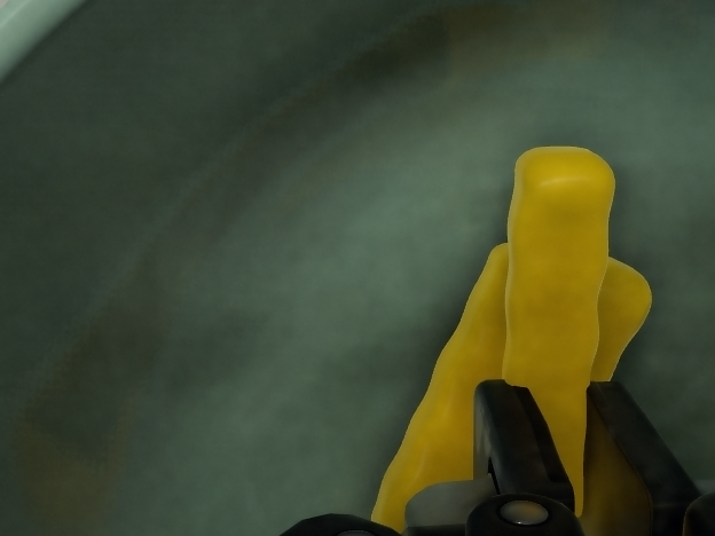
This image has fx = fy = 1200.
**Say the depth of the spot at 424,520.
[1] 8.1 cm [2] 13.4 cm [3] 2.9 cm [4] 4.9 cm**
2

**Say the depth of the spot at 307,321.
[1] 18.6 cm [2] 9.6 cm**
1

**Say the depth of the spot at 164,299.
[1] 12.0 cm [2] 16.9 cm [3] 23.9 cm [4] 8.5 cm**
2

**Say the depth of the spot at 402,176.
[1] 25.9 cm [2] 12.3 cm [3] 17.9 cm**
3

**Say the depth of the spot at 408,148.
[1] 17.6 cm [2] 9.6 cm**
1

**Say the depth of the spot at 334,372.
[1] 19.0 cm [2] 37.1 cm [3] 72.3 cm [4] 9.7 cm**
1

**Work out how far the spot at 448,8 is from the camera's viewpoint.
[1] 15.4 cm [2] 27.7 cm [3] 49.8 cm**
1

